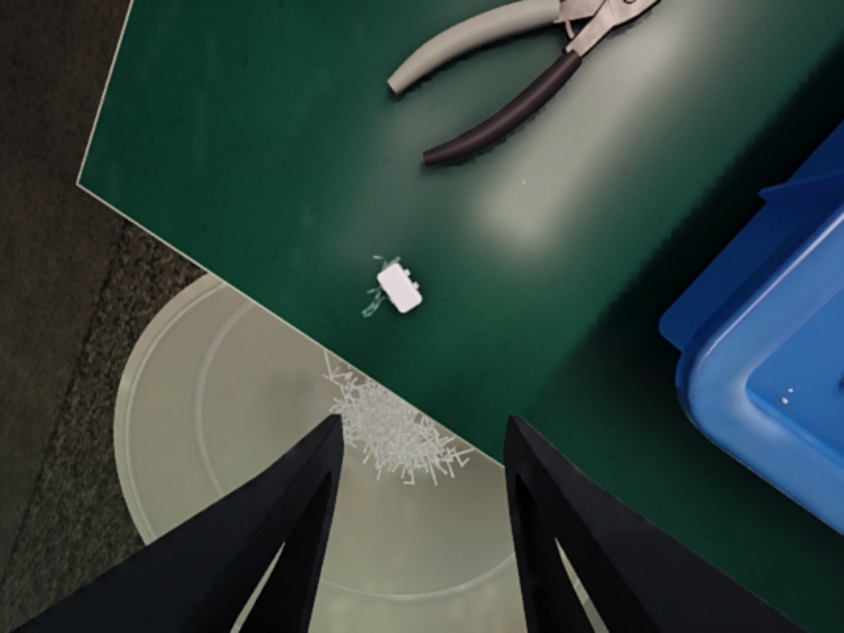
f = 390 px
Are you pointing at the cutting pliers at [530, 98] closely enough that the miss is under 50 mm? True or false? False.
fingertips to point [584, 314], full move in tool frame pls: 79 mm to the right; 11 mm down; 95 mm forward.
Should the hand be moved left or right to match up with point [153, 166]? Left.
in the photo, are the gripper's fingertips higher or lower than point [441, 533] Higher.
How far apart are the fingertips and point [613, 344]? Roughly 132 mm.
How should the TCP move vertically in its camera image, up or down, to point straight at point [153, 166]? Up.
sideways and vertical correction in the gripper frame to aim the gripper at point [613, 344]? 94 mm to the right; 25 mm down.
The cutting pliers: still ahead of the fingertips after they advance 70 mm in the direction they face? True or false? True.
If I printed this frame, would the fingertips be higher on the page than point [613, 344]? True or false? False.
